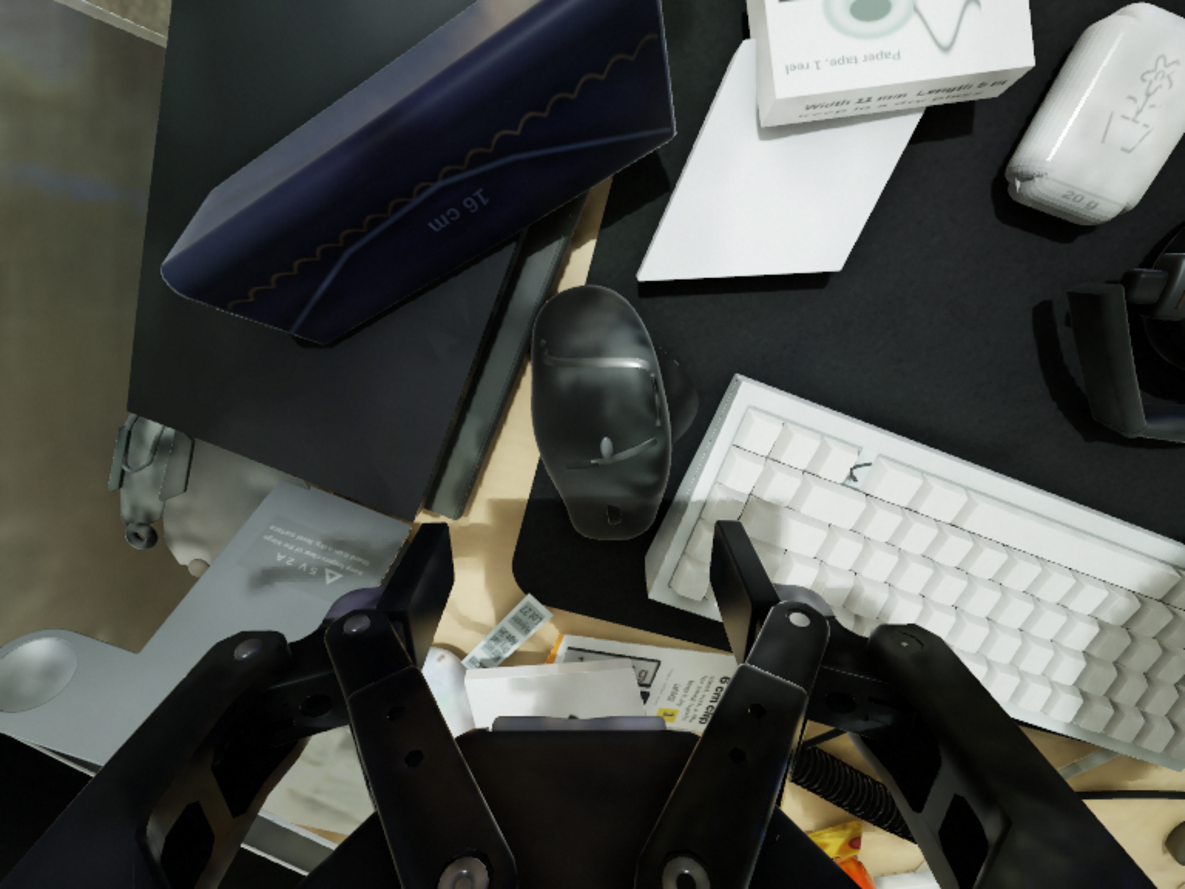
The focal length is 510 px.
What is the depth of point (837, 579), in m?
0.244
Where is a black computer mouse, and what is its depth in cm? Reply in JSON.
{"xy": [602, 460], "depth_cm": 21.5}
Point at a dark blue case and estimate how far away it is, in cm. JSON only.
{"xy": [471, 138], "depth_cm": 14.5}
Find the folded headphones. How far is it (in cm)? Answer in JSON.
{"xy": [1164, 323], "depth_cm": 21.0}
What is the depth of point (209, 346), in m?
0.220
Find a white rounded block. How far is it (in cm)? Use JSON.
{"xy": [1094, 155], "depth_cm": 18.5}
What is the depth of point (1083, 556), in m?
0.242
